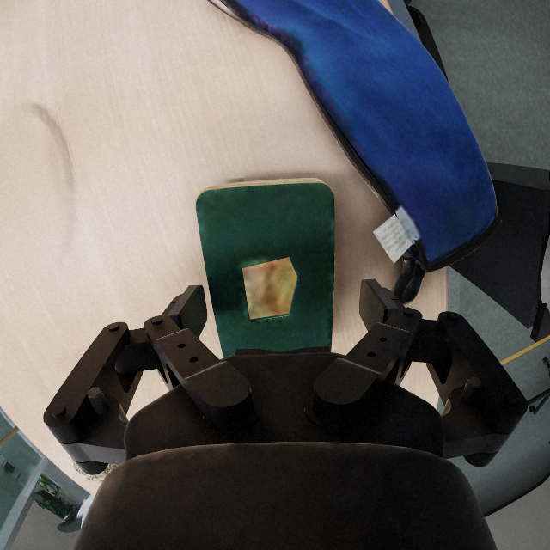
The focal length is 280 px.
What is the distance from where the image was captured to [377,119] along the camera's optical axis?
125mm

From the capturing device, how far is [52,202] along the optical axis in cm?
15.8

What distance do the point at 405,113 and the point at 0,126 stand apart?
31.3 centimetres

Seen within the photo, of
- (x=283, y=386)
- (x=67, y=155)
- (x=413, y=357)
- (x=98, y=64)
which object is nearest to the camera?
(x=283, y=386)

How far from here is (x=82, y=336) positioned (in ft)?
0.672

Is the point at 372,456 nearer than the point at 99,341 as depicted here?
Yes

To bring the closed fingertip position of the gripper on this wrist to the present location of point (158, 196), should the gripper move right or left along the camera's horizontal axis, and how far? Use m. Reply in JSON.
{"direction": "left", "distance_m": 0.077}

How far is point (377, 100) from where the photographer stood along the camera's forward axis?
12.1cm

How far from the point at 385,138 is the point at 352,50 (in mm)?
54

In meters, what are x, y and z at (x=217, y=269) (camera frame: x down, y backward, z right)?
(-0.003, -0.144, -0.030)

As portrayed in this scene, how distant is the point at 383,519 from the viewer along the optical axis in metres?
0.018

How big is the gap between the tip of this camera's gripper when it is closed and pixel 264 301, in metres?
0.011

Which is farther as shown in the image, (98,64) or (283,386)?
(98,64)

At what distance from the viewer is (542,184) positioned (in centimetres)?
16.2

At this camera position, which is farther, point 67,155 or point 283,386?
point 67,155

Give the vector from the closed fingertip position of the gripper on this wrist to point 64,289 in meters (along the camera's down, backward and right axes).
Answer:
(0.001, -0.033, -0.181)

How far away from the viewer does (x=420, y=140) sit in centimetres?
12.7

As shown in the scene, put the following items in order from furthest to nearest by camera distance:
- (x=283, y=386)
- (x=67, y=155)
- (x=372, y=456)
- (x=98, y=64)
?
(x=67, y=155) > (x=98, y=64) > (x=283, y=386) > (x=372, y=456)

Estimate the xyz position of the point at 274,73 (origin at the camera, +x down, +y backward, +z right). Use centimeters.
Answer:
(-11.5, -13.0, 0.0)

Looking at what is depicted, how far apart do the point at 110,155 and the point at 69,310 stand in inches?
5.49

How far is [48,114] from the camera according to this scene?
13.2 cm

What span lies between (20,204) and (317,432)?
0.264 meters

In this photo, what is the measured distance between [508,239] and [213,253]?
281mm

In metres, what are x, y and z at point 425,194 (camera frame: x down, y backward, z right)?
(-0.045, -0.134, 0.084)

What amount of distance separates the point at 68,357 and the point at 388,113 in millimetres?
332

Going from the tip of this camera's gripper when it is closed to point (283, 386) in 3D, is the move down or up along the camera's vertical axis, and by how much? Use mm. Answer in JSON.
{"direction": "down", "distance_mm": 20}

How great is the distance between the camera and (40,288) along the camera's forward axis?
187 mm
